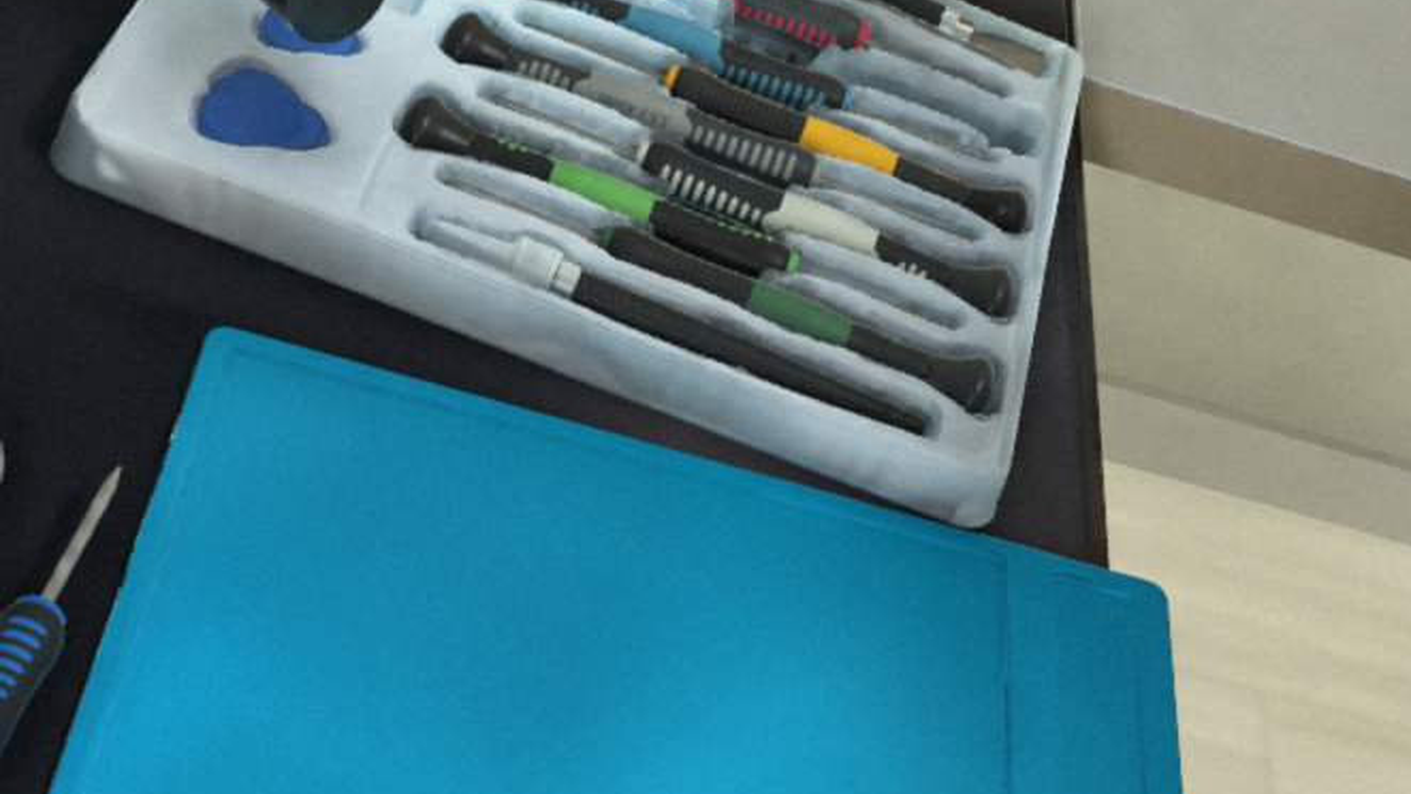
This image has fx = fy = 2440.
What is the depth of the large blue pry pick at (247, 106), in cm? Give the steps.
Actual size ≈ 2.8 cm
Edge pixels: (198, 102), (320, 113)
Size in the image = √((320 - 198)² + (113 - 102)²) = 122 px
Distance from the camera = focal length · actual size / size in the image = 2440 · 2.8 / 122 = 56.0 cm
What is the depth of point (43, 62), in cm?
57.7
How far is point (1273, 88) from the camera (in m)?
0.76
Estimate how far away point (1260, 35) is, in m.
0.78
